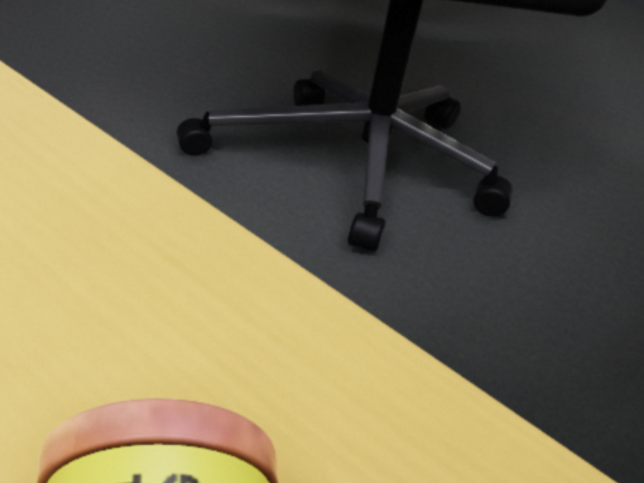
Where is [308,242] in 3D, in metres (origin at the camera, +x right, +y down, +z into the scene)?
(-0.026, 0.001, 1.405)

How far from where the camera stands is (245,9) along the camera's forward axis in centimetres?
198.1

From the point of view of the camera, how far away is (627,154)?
171.2 centimetres

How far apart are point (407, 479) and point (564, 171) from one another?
1.50 m

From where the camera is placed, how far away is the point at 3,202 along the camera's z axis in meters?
0.27

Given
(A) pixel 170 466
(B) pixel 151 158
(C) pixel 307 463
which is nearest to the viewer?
(A) pixel 170 466

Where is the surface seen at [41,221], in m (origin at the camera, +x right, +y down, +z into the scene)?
(-0.092, -0.007, 0.266)

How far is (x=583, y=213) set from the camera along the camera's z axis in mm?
1557

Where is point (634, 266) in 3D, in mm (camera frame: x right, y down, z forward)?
(497, 42, 1470)

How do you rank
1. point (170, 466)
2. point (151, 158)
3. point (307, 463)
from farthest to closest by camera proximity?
point (151, 158), point (307, 463), point (170, 466)

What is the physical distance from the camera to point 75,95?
163.7 cm

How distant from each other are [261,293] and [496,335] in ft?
3.59

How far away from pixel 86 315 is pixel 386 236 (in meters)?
1.22

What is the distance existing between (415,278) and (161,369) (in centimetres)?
116.2

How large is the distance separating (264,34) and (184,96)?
1.039 feet

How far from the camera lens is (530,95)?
1.83 metres

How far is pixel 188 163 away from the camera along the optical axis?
4.990ft

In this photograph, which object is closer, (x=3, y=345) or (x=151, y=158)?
(x=3, y=345)

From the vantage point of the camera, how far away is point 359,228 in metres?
1.37

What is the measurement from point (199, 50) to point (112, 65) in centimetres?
20.0

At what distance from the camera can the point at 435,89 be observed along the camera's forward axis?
161.8cm
